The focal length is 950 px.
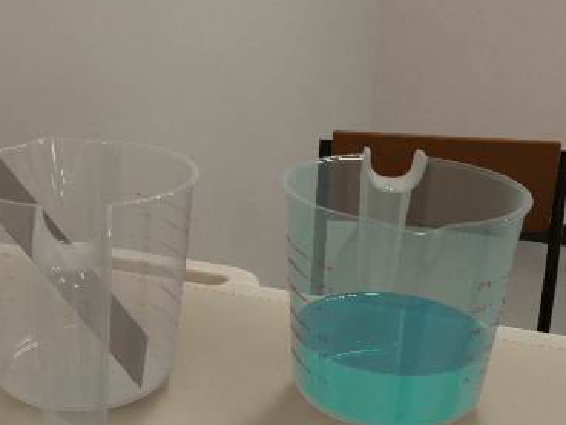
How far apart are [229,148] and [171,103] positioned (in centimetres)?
36.8

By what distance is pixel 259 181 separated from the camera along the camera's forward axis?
7.529 ft

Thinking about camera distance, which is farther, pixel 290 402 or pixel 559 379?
pixel 559 379

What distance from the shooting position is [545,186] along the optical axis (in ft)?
5.391

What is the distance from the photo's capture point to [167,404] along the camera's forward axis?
36.6cm

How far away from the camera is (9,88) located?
1157 mm

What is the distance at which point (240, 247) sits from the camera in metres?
2.205

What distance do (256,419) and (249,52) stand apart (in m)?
1.772

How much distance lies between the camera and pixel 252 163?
7.256ft

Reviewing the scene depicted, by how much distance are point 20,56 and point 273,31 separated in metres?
1.133

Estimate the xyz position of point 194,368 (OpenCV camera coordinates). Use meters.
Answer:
(-0.037, 0.065, 0.395)

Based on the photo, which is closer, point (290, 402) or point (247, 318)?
point (290, 402)

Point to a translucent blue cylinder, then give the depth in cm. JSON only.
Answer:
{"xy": [375, 329], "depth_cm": 33.4}

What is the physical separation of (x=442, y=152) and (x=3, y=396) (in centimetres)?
133.1

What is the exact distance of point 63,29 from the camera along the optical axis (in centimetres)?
127.0

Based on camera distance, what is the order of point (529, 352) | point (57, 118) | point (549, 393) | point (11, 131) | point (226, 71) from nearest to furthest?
point (549, 393)
point (529, 352)
point (11, 131)
point (57, 118)
point (226, 71)

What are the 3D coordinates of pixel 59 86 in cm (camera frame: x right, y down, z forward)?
(-30.2, -17.0, 127.6)

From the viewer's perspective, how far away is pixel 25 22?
117.3 cm
